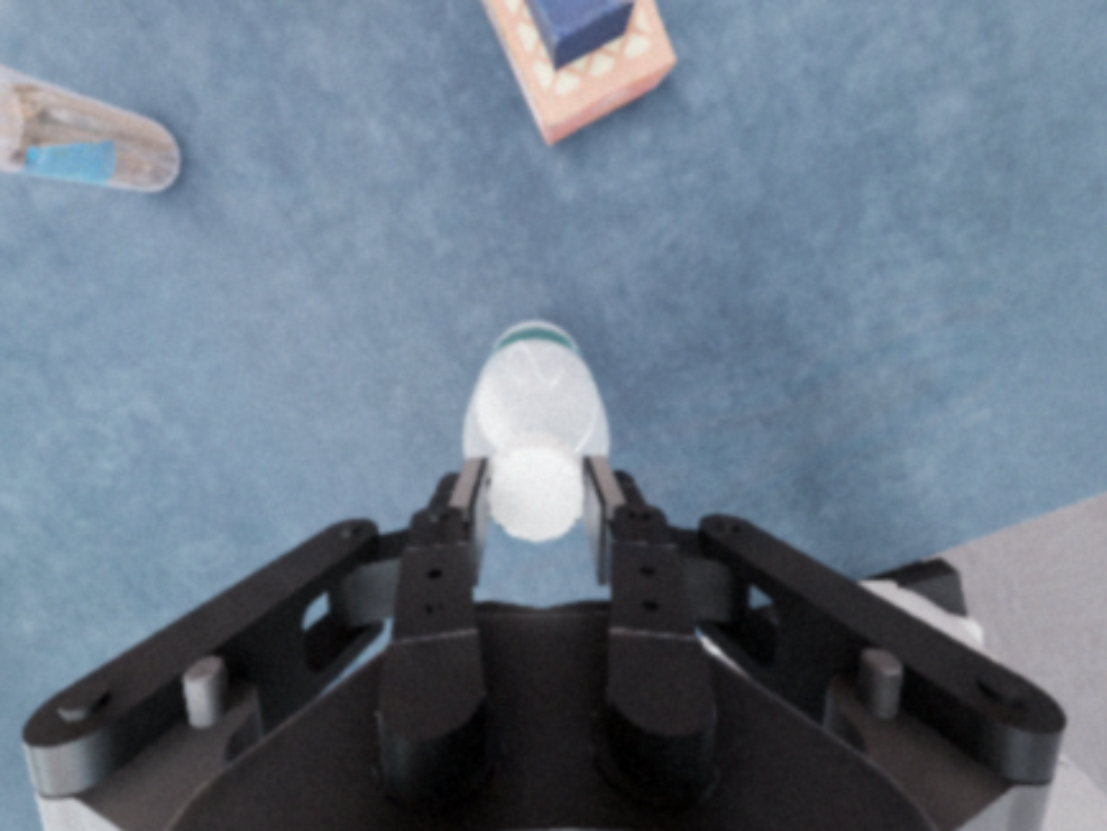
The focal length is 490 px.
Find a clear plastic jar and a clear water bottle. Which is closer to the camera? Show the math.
Clear plastic jar: pixel (70, 152), depth ≈ 29.4 cm
Clear water bottle: pixel (512, 400), depth ≈ 17.3 cm
Depths: 17.3 < 29.4
Answer: clear water bottle
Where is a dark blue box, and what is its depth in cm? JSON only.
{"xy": [566, 14], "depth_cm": 26.7}
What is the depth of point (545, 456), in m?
0.14
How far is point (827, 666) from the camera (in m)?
0.08
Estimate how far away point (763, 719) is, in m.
0.06
